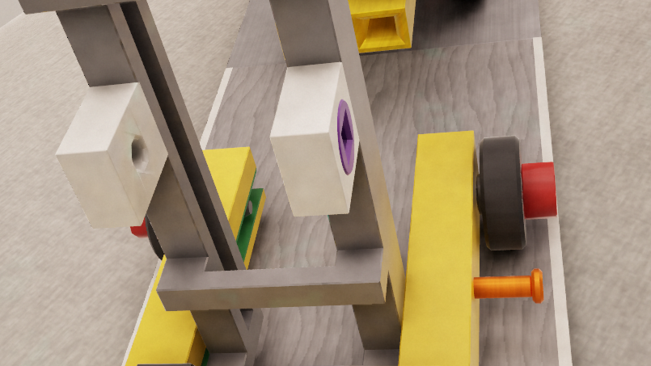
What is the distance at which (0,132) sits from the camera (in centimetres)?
36.4

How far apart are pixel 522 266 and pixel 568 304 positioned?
18mm

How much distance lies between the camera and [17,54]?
1.405 ft

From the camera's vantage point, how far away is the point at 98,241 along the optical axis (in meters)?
0.294

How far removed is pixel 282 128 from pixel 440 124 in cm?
15.5

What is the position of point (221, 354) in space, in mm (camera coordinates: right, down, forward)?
(-25, 41, 216)

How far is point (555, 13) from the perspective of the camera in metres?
0.345

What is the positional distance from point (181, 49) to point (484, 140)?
18.0cm

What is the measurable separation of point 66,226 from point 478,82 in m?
0.146

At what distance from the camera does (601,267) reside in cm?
25.3

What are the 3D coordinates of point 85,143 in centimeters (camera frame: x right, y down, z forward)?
(-4.0, -0.7, 15.2)

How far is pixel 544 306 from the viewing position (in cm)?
23.0

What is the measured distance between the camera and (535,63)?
0.307m

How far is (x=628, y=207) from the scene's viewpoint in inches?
10.55

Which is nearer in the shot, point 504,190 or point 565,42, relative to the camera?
point 504,190

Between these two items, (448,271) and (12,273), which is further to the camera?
(12,273)

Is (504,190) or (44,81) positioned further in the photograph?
(44,81)

